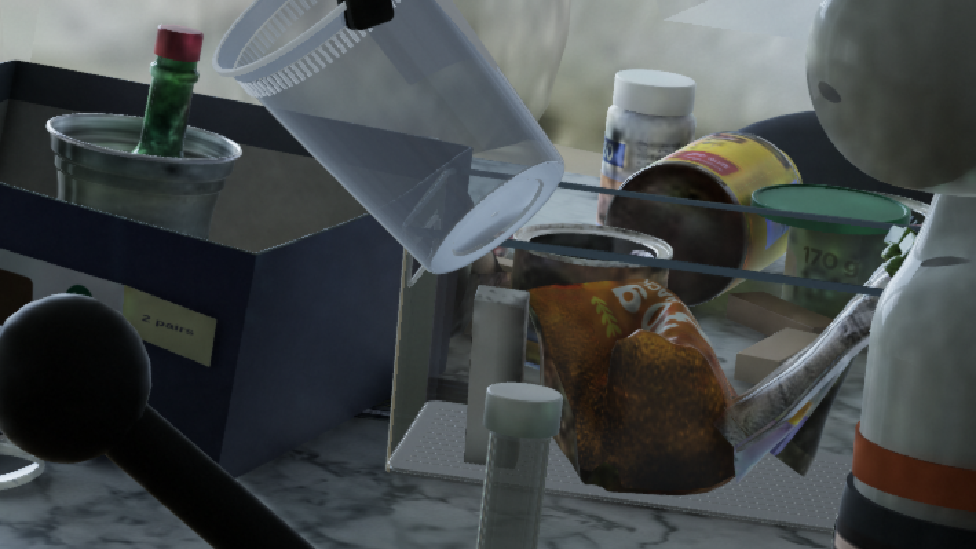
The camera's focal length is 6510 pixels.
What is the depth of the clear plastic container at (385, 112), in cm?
307.9
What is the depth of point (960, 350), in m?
2.604
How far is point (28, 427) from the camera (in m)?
2.127
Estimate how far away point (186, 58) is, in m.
3.291
